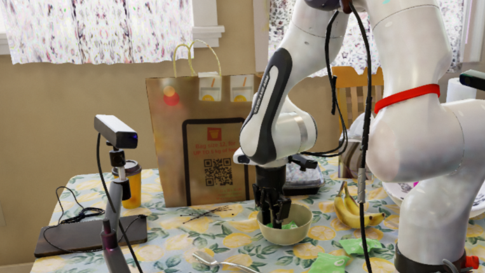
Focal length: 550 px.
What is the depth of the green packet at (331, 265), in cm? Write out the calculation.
Physical span ≈ 7.9 cm
Edge pixels: (312, 263), (345, 268)
Span in pixels = √((345 - 312)² + (268 - 263)²) = 33 px
Distance = focal length × physical span / span in pixels = 550 × 7.9 / 33 = 131.7 cm
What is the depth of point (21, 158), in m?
2.307
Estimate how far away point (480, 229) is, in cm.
150.8
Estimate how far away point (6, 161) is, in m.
2.298
